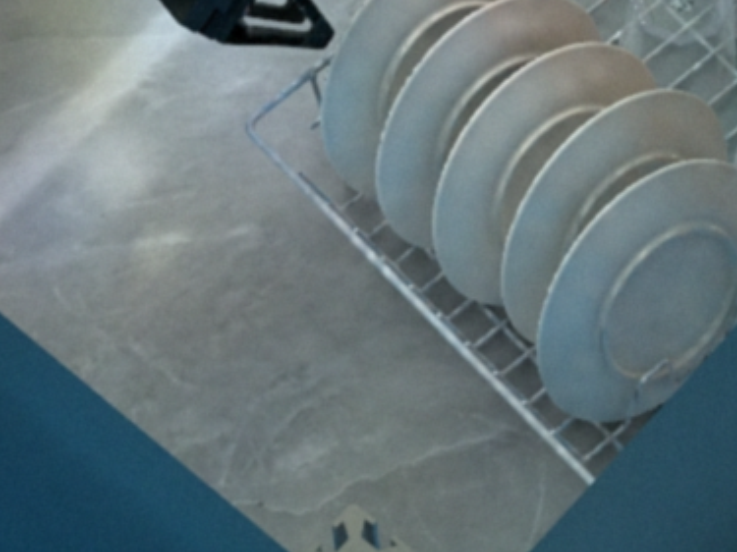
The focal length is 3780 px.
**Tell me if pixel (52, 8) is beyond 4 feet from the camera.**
Yes

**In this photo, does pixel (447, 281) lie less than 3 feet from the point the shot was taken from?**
No

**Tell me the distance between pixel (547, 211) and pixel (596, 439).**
Estimated: 0.6 feet.

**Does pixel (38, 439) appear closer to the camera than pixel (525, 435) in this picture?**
Yes

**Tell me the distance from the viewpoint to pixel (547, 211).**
Roughly 7.4 feet.

